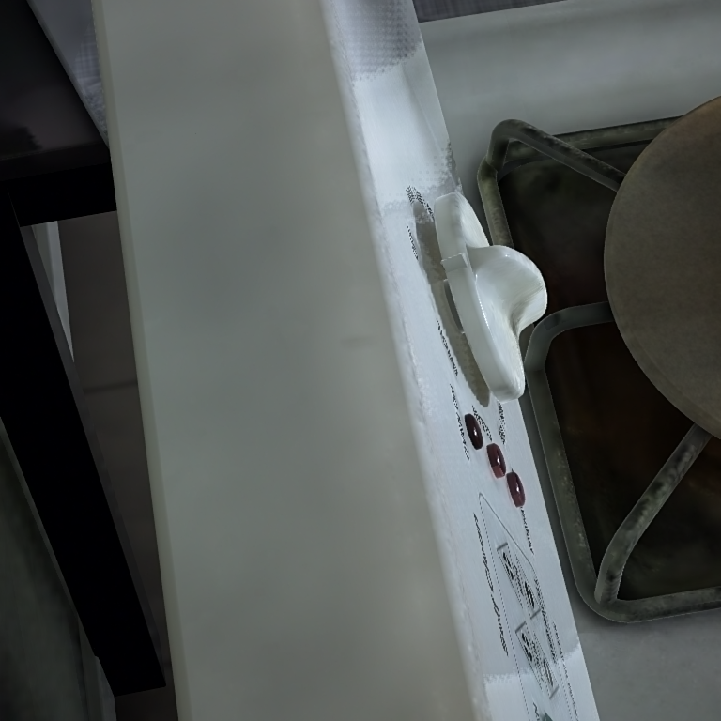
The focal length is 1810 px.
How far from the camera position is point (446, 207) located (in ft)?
1.47

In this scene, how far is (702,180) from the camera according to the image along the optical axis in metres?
0.69

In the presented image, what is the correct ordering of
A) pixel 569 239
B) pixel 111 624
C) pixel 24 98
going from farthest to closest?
pixel 111 624
pixel 24 98
pixel 569 239

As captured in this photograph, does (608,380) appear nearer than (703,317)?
No

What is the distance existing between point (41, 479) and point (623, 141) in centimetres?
64.6

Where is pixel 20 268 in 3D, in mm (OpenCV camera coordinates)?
(-203, -55, 1077)

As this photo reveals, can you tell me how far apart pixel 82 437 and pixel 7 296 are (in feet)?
0.57

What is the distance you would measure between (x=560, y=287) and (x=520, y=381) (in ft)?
0.93

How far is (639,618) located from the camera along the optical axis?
636 millimetres

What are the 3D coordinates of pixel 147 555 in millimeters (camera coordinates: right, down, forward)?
(-198, 181, 1682)

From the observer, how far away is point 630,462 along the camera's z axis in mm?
689

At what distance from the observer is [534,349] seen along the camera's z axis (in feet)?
2.23

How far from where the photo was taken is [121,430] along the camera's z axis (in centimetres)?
175.8

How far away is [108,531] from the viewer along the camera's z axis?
1.36m

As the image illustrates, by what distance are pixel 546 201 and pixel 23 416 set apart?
0.56m

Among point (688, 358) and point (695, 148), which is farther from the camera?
point (695, 148)

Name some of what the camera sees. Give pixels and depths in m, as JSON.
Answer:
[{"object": "oven knob", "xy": [497, 315], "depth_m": 0.445}, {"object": "grate", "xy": [535, 360], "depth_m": 0.686}]

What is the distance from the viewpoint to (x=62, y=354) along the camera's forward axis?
1179 mm
